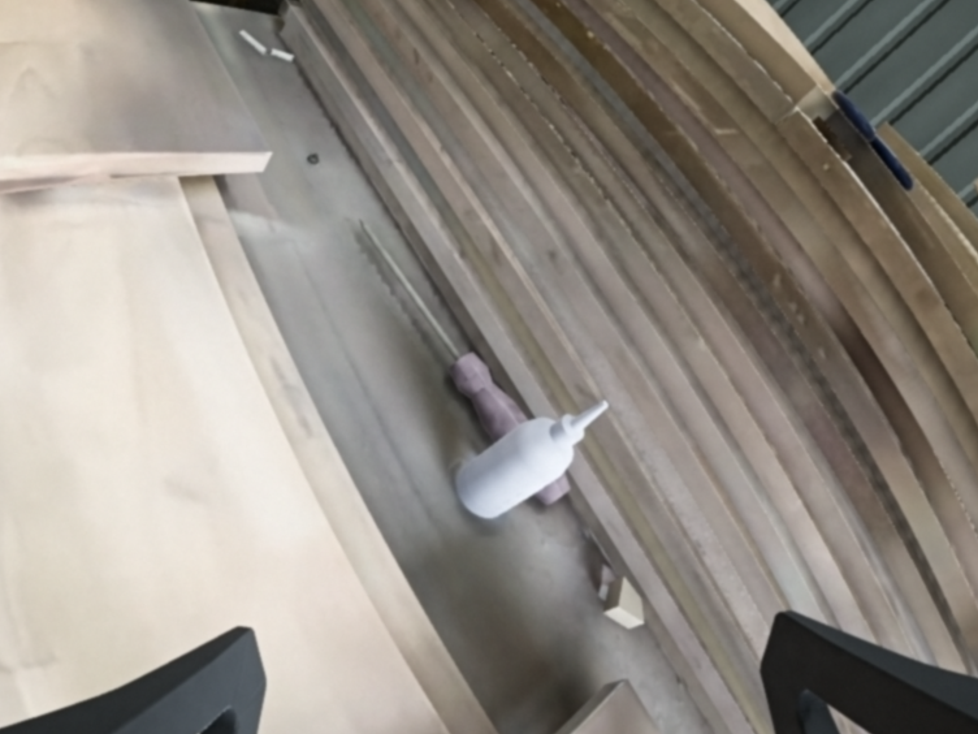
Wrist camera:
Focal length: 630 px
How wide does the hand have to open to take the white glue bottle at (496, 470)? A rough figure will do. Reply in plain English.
Looks like 0.04 meters.
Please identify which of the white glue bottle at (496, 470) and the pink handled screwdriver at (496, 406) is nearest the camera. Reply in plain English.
The white glue bottle is the nearer one.
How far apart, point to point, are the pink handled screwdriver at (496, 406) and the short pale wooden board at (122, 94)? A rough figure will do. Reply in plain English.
I get 0.32 meters.
